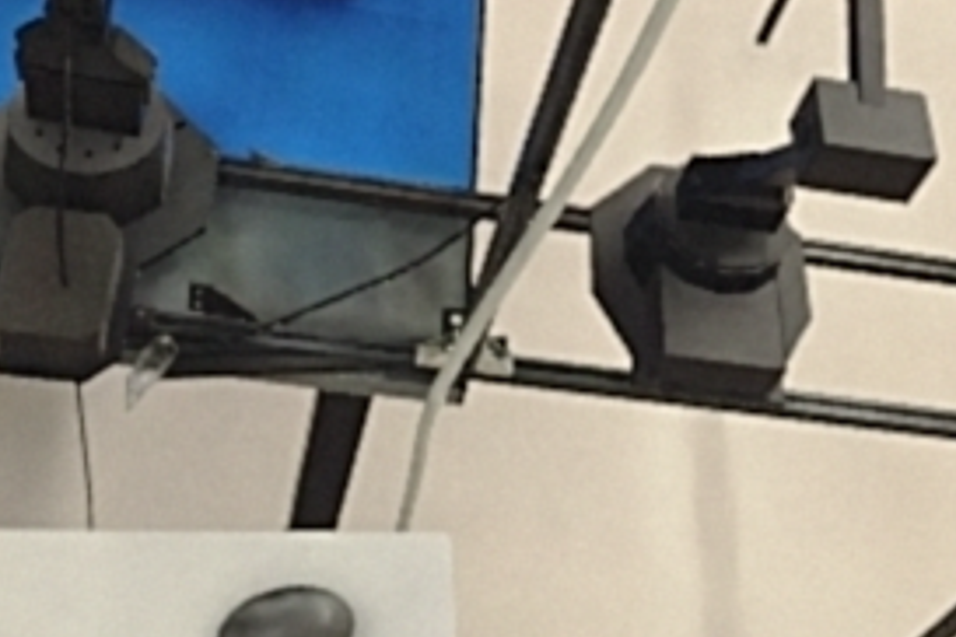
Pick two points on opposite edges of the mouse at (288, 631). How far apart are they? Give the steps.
True span ≈ 9.6 cm
Endpoints: (217, 631), (352, 631)
Span in the image = 352 − 217 = 135 px
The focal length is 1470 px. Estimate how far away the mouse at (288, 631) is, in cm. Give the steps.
Distance from the camera = focal length × true span ÷ span in the image = 1470 × 9.6 ÷ 135 = 104.5 cm
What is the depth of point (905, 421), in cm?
125.8
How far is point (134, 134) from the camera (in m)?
1.166
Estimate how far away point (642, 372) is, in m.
1.225
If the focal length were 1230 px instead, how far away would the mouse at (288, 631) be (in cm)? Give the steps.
Distance from the camera = focal length × true span ÷ span in the image = 1230 × 9.6 ÷ 135 = 87.5 cm
